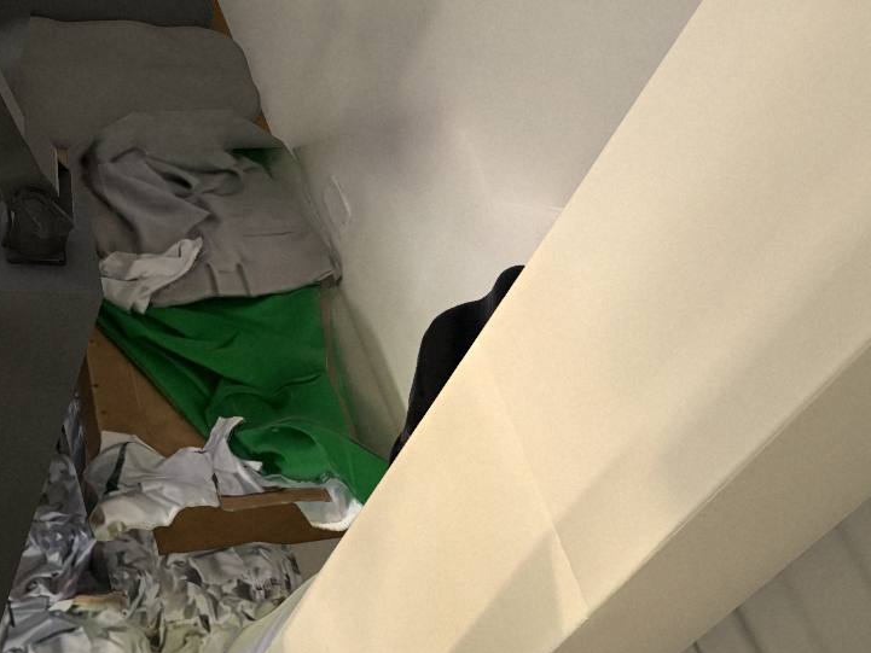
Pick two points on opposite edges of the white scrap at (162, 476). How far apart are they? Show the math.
Real size ≈ 20.0 cm
Opposite edges: (93, 490), (211, 467)
Apparent size = √((211 - 93)² + (490 - 467)²) = 120 px
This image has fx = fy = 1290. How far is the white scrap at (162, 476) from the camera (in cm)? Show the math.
Depth = focal length × real size / apparent size = 1290 × 20.0 / 120 = 215.0 cm
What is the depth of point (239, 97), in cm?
279.7
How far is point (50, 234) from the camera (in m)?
1.380
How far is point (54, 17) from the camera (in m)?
2.726
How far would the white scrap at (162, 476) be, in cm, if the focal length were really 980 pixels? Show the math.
Depth = focal length × real size / apparent size = 980 × 20.0 / 120 = 163.3 cm
